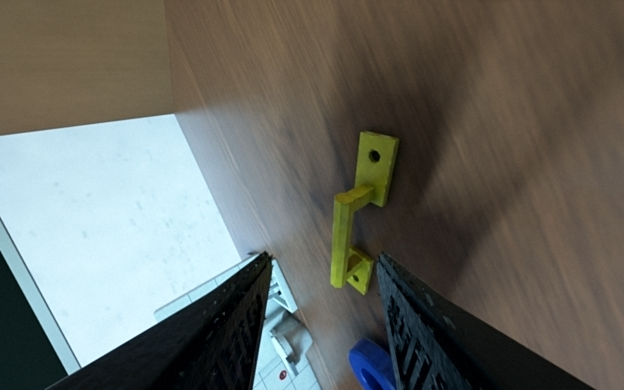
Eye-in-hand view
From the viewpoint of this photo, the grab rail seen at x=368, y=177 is 12.5 cm away.
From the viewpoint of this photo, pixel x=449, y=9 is 7.5 cm away.
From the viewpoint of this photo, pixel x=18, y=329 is 54.2 cm away.
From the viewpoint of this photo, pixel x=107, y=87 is 41.9 cm away.
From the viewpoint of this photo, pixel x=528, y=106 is 6.9 cm away.
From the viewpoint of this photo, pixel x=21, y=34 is 27.9 cm away.
